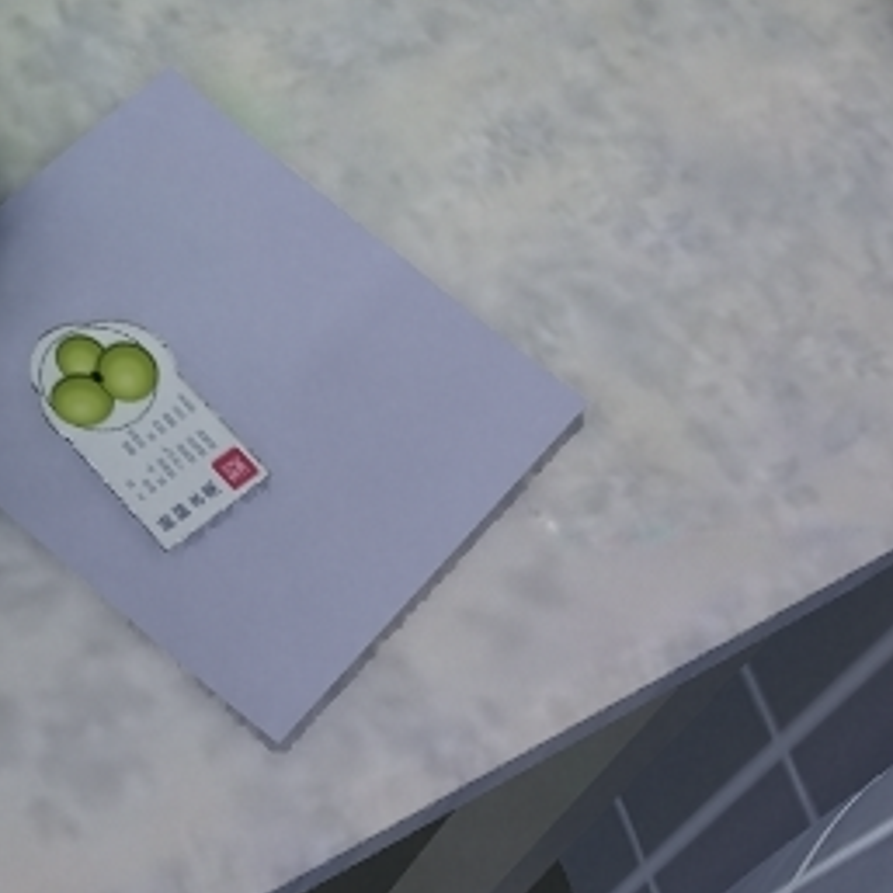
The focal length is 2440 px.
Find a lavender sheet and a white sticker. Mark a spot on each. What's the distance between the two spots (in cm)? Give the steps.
Lavender sheet: at (432, 408), depth ≈ 68.6 cm
White sticker: at (105, 425), depth ≈ 66.6 cm
Offset across the image ≈ 9.2 cm
Depth offset = 68.6 - 66.6 = 2.0 cm
Total distance = √(offset across the image² + depth offset²) = √(9.2² + 2.0²) = 9.4 cm
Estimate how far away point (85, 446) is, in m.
0.66
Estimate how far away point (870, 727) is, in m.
0.95
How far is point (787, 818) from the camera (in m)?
1.02
